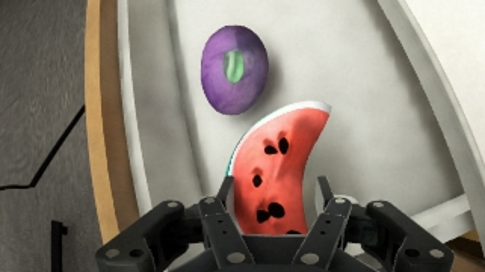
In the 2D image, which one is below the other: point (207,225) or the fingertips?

Point (207,225) appears below the fingertips in the 2D image.

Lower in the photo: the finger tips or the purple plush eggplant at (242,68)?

The finger tips are lower in the photo.

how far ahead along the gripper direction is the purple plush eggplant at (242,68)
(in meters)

That'd be 0.07 meters.

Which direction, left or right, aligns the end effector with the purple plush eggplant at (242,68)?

Left, I think.

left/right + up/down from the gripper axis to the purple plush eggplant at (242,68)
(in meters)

Move the gripper 0.03 meters left and 0.08 meters up.

